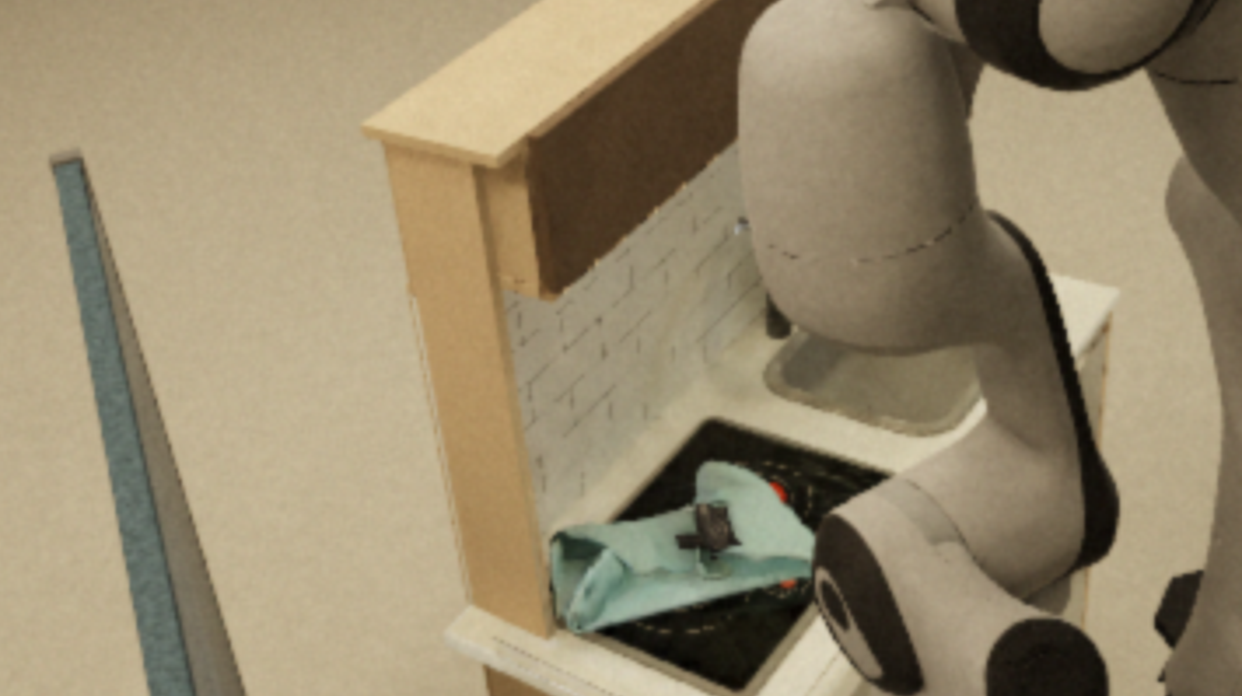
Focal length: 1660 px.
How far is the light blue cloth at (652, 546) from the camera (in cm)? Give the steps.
Real size ≈ 19.3 cm
Endpoints: (553, 570), (793, 512)
Size in pixels = √((793 − 553)² + (570 − 512)²) = 247 px
Distance from the camera = focal length × real size / size in pixels = 1660 × 19.3 / 247 = 129.7 cm
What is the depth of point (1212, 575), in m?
1.03
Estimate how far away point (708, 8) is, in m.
1.13
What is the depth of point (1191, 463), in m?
2.29
